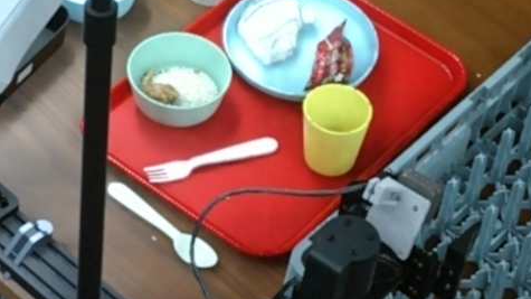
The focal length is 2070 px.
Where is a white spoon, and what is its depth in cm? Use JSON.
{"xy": [185, 248], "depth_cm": 225.2}
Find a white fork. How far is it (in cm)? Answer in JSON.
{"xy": [240, 151], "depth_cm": 234.9}
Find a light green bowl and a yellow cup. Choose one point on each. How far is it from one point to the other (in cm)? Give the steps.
Light green bowl: pixel (159, 48), depth ~ 242.0 cm
Yellow cup: pixel (339, 140), depth ~ 228.5 cm
Gap in the image plane ~ 22.7 cm
Depth gap = 242.0 - 228.5 = 13.5 cm
Distance = sqrt(gap in the image plane**2 + depth gap**2) = sqrt(22.7**2 + 13.5**2) = 26.4 cm
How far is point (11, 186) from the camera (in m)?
2.30
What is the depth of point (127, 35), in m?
2.48
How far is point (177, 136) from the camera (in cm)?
236.8
